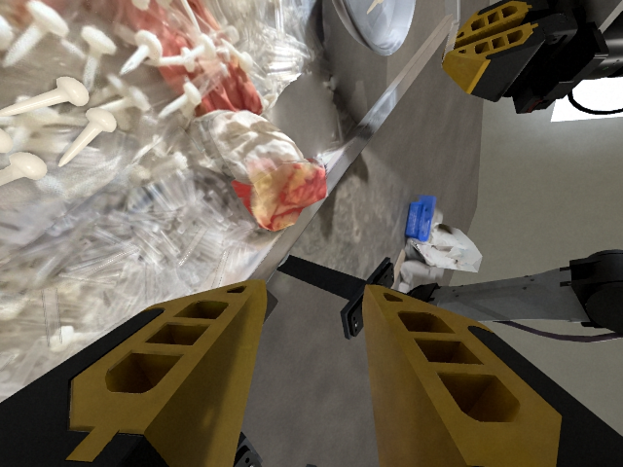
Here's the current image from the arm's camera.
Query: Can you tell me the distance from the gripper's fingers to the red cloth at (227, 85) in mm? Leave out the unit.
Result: 230
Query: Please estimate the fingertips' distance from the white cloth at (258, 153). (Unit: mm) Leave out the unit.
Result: 202
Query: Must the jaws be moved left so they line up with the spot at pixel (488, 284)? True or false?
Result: false
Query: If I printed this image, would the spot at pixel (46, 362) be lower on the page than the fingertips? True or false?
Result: true
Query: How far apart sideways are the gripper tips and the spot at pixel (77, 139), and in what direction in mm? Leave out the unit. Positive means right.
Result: -151
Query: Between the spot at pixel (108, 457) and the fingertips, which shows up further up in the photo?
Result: the fingertips
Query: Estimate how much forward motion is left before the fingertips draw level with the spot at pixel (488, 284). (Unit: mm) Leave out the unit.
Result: 244
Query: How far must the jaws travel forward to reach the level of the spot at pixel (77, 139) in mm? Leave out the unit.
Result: 85
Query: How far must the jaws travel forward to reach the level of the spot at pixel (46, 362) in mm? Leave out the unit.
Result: 18
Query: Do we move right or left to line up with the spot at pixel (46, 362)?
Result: left
